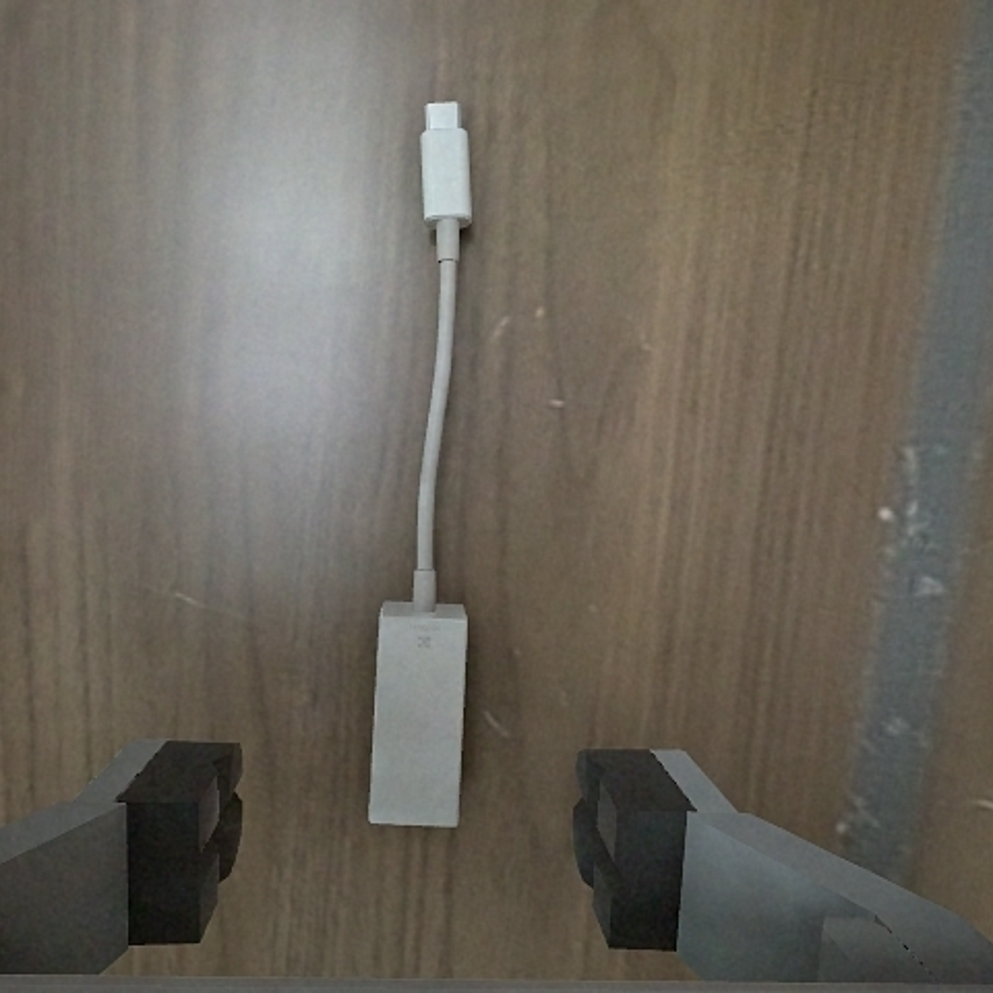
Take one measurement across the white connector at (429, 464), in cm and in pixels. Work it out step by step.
Real size ≈ 16.5 cm
Opposite edges: (413, 825), (447, 103)
Apparent size = √((447 − 413)² + (825 − 103)²) = 723 px
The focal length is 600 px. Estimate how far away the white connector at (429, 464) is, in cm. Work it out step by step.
Distance from the camera = focal length × real size / apparent size = 600 × 16.5 / 723 = 13.7 cm
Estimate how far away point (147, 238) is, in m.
0.141
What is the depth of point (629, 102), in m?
0.140
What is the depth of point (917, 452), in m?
0.149
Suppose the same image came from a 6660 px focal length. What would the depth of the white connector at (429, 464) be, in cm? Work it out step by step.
Distance from the camera = focal length × real size / apparent size = 6660 × 16.5 / 723 = 152.0 cm
